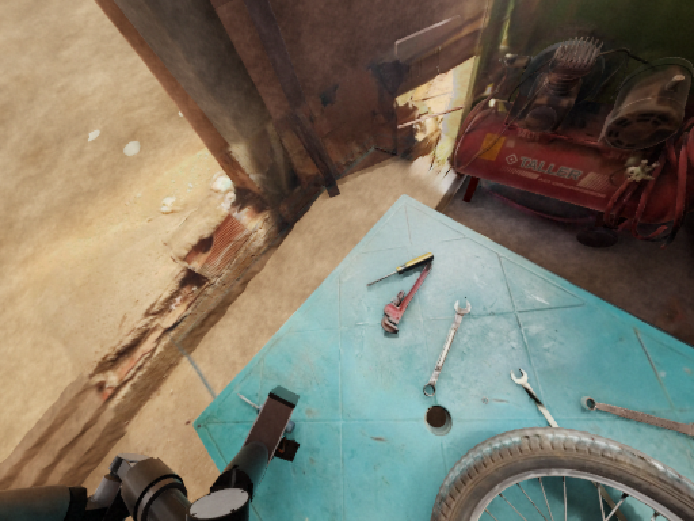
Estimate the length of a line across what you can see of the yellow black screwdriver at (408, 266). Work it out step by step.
Real size ≈ 16.9 cm
Opposite edges: (366, 285), (433, 255)
Size in pixels = √((433 - 366)² + (285 - 255)²) = 73 px
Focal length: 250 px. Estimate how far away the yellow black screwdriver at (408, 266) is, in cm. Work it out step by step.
Depth = focal length · real size / size in pixels = 250 · 16.9 / 73 = 57.9 cm
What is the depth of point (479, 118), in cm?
107.6
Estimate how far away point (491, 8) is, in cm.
91.6
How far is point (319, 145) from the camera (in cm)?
115.5
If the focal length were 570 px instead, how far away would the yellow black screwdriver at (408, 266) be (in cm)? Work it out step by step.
Depth = focal length · real size / size in pixels = 570 · 16.9 / 73 = 132.0 cm
